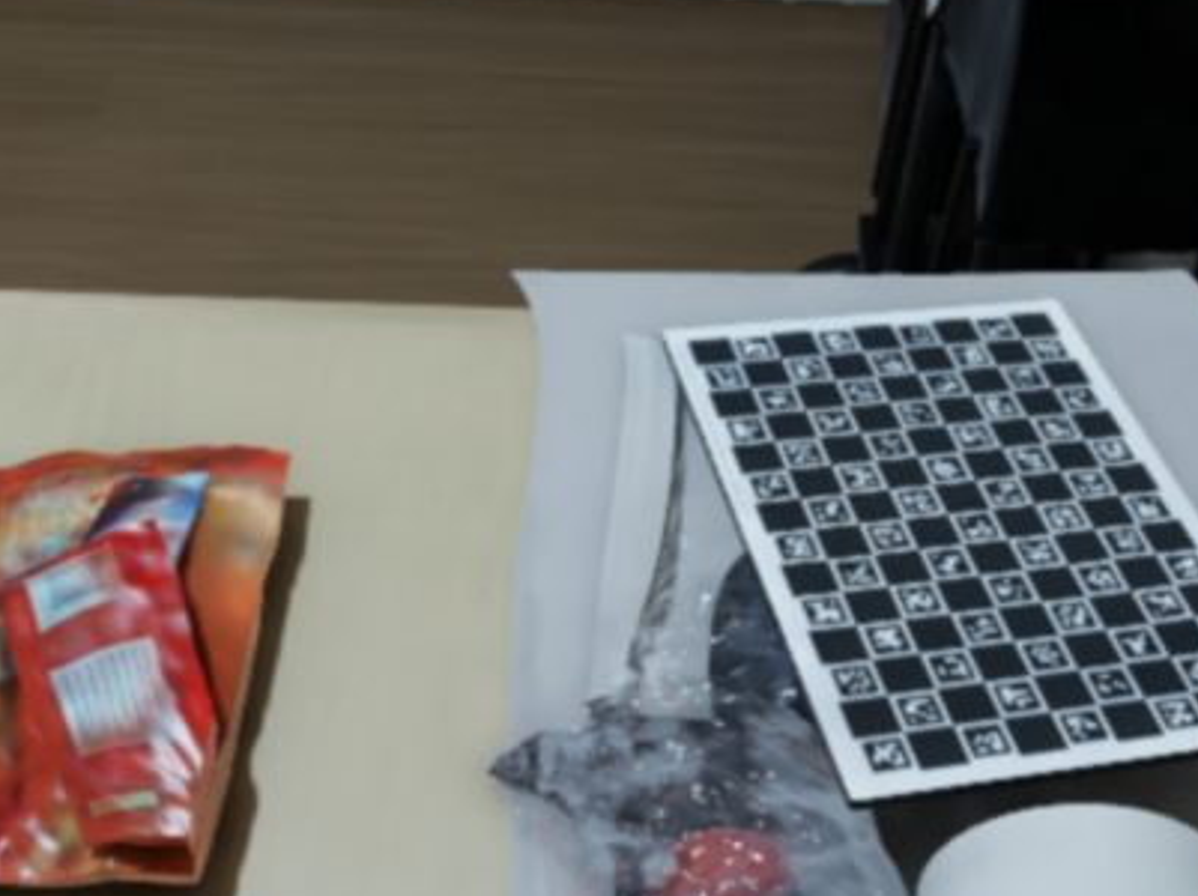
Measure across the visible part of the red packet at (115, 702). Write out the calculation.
Real span: about 6.4 cm
Endpoints: (39, 727), (202, 675)
Span in the image = sqrt((202 - 39)^2 + (727 - 675)^2) = 171 px
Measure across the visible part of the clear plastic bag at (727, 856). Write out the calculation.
Real span: about 12.7 cm
Endpoints: (543, 873), (880, 843)
Span in the image = sqrt((880 - 543)^2 + (873 - 843)^2) = 338 px
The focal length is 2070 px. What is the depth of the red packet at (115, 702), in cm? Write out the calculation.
Depth = focal length * real span / span in the image = 2070 * 6.4 / 171 = 77.5 cm
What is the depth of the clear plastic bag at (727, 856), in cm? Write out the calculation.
Depth = focal length * real span / span in the image = 2070 * 12.7 / 338 = 77.8 cm
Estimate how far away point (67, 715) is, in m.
0.770
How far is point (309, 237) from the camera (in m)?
2.144
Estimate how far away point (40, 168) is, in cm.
218.0
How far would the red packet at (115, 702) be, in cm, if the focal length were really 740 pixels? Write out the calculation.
Depth = focal length * real span / span in the image = 740 * 6.4 / 171 = 27.7 cm
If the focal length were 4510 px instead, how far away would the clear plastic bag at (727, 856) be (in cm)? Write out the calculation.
Depth = focal length * real span / span in the image = 4510 * 12.7 / 338 = 169.5 cm
